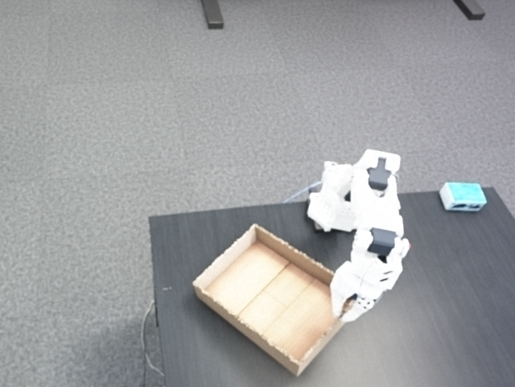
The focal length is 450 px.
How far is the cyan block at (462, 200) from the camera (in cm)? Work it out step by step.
Actual size ~ 5.6 cm
Edge pixels: (462, 210), (463, 184)
Apparent size = sqrt((463 - 462)**2 + (210 - 184)**2) = 26 px
Distance = focal length * actual size / apparent size = 450 * 5.6 / 26 = 96.9 cm
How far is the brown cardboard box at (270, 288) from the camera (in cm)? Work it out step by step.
Actual size ~ 23.6 cm
Edge pixels: (224, 252), (331, 337)
Apparent size = sqrt((331 - 224)**2 + (337 - 252)**2) = 137 px
Distance = focal length * actual size / apparent size = 450 * 23.6 / 137 = 77.5 cm
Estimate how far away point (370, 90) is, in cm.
188.9
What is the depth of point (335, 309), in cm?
70.1
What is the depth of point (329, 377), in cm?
75.5
